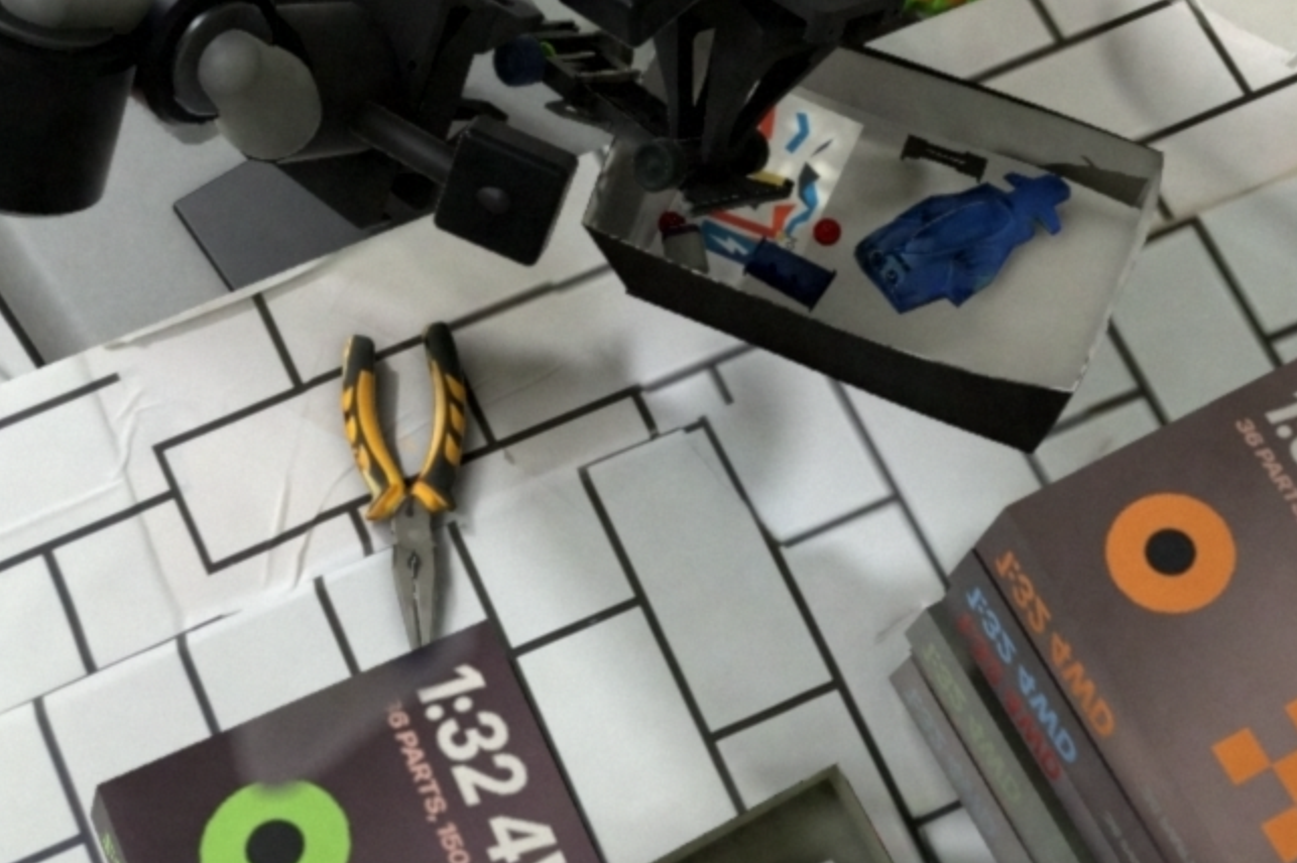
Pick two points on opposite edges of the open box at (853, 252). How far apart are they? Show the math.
Real size ≈ 15.5 cm
Edges: (808, 368), (927, 66)
Size in the image = √((927 − 808)² + (368 − 66)²) = 325 px
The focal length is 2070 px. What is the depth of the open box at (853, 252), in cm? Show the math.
Depth = focal length × real size ÷ size in the image = 2070 × 15.5 ÷ 325 = 98.7 cm
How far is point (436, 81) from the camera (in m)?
0.79
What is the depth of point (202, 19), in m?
0.68
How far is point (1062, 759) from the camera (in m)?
0.77
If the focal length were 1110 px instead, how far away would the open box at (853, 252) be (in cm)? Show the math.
Depth = focal length × real size ÷ size in the image = 1110 × 15.5 ÷ 325 = 52.9 cm
